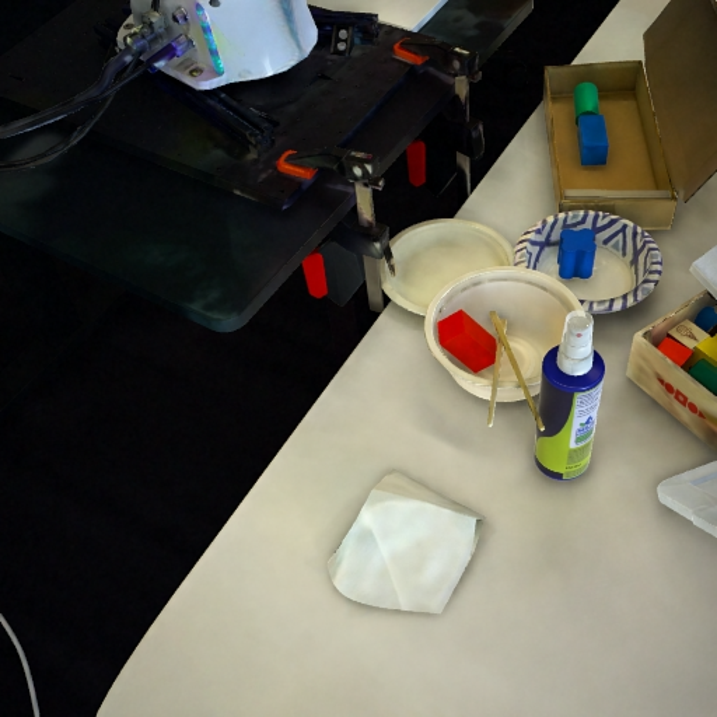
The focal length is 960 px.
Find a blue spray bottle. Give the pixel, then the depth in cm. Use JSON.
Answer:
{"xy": [556, 448], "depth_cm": 83.5}

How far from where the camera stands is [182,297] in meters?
0.87

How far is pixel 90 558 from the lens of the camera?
1.73 meters

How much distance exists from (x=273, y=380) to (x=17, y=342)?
1.932 feet

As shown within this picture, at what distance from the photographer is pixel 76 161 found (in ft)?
3.31

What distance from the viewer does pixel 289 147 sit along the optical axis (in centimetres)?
97.0

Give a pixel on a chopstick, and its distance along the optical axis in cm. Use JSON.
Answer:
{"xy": [509, 350], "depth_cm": 91.4}

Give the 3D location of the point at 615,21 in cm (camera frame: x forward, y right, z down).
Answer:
(133.9, 35.8, -46.9)

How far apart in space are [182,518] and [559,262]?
98.6 cm

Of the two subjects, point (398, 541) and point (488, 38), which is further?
point (488, 38)

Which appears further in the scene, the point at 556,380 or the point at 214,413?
the point at 214,413

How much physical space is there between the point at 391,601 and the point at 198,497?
3.394ft

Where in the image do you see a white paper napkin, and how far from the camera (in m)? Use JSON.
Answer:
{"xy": [406, 535], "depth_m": 0.830}

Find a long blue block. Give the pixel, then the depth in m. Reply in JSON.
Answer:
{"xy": [591, 128], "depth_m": 1.142}

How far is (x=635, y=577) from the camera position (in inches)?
31.76

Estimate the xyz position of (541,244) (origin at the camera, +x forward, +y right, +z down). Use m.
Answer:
(1.039, 0.198, -0.123)

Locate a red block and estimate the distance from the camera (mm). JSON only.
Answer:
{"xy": [479, 343], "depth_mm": 923}

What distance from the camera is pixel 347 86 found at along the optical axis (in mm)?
1028

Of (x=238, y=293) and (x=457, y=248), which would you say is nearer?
(x=238, y=293)

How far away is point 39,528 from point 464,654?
1208 mm

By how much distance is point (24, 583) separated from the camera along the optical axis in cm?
170.6

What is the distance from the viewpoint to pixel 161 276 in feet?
2.91
